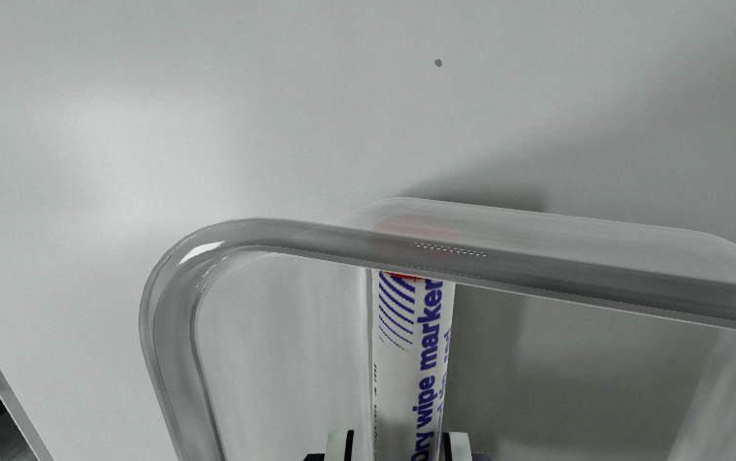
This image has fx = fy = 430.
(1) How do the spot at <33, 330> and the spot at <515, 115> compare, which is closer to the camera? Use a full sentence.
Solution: For the spot at <33, 330> versus the spot at <515, 115>, closer to the camera is the spot at <515, 115>.
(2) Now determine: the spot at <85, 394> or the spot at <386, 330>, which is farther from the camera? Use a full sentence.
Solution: Comparing how far the spot at <85, 394> and the spot at <386, 330> are from the camera, the farther is the spot at <85, 394>.
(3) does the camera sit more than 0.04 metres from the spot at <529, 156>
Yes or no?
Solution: Yes
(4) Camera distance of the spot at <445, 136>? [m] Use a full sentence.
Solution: Along the camera's viewing axis, the spot at <445, 136> is 0.091 metres out.
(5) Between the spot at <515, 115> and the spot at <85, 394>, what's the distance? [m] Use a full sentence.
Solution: In the real scene, the spot at <515, 115> and the spot at <85, 394> are separated by 0.213 metres, point to point.
